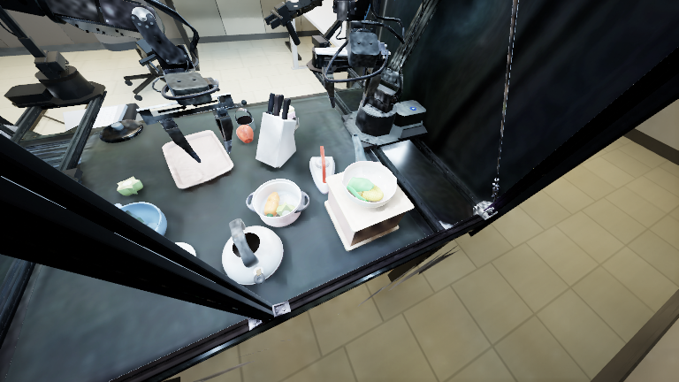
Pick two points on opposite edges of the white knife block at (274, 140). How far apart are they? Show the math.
Real span ~ 10.5 cm
Edge pixels: (259, 138), (295, 144)
Apparent span = sqrt((295 - 259)**2 + (144 - 138)**2) = 36 px
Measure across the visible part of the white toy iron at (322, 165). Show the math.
Real span ~ 13.3 cm
Edge pixels: (322, 146), (322, 192)
Apparent span = 192 - 146 = 46 px
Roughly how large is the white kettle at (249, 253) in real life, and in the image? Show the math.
Real span ~ 11.9 cm
Edge pixels: (223, 247), (281, 260)
Apparent span = sqrt((281 - 223)**2 + (260 - 247)**2) = 59 px
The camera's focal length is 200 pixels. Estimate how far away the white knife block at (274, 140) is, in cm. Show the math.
Distance = focal length * real span / apparent span = 200 * 10.5 / 36 = 58.3 cm
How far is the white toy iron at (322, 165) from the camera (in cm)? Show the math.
Distance = focal length * real span / apparent span = 200 * 13.3 / 46 = 57.8 cm
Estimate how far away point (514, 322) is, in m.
1.079
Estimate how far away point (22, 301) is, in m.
0.372
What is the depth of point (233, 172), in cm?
58.6
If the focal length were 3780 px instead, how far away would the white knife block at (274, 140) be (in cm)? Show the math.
Distance = focal length * real span / apparent span = 3780 * 10.5 / 36 = 1102.5 cm
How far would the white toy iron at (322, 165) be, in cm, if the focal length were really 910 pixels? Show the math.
Distance = focal length * real span / apparent span = 910 * 13.3 / 46 = 263.1 cm
